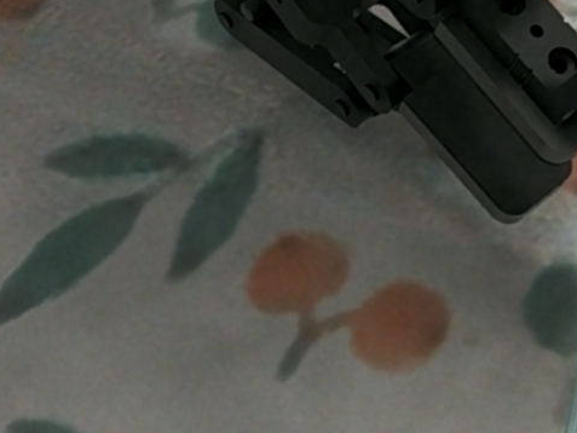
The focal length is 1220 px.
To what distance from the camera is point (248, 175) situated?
12.49 inches

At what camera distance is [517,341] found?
277 millimetres

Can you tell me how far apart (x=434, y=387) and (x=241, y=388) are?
0.044 m

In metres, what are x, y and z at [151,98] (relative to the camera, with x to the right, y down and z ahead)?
(-0.037, -0.032, 0.338)

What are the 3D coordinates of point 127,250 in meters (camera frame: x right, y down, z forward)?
(-0.039, 0.008, 0.307)

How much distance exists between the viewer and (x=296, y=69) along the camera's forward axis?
1.014 ft

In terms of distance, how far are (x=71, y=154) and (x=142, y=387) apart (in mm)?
76

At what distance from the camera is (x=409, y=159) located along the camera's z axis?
314mm

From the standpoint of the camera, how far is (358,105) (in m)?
0.294

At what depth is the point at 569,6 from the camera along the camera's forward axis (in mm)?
342

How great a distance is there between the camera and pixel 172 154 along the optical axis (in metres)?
0.325

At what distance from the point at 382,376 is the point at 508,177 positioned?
0.176 feet

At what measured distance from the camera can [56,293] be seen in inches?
11.88

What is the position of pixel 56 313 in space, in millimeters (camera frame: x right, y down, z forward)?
(-55, 23, 298)

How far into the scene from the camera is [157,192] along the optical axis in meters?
0.317
